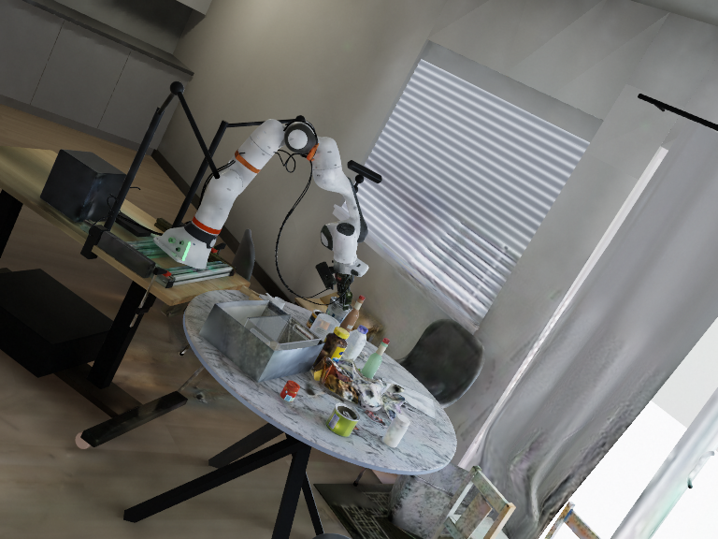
I wonder if the spot at (78,335) is further away from the camera than the grey storage box at (240,351).
=> Yes.
Need the farther of the white bottle at (389,437) and the spot at (165,418) from the camera.
=> The spot at (165,418).
Estimate the camera's range to the spot at (56,501).
=> Roughly 2.52 metres.
Can you tell me whether the spot at (423,502) or the spot at (86,166) is closer to the camera?
=> The spot at (86,166).
How far do you reckon the grey storage box at (240,351) is from the spot at (254,156)?
=> Roughly 0.78 metres.
